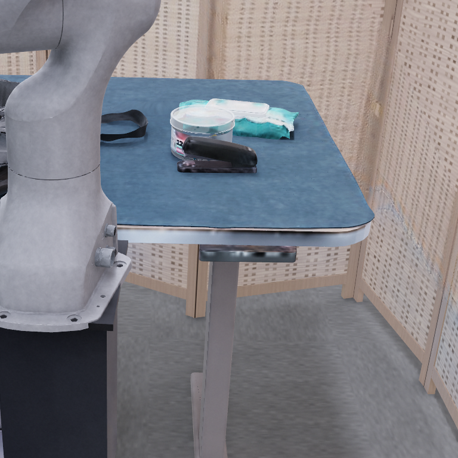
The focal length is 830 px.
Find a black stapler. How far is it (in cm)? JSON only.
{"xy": [201, 147], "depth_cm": 131.3}
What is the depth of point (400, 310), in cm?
215.9
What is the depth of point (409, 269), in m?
2.096
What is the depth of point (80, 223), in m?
0.948
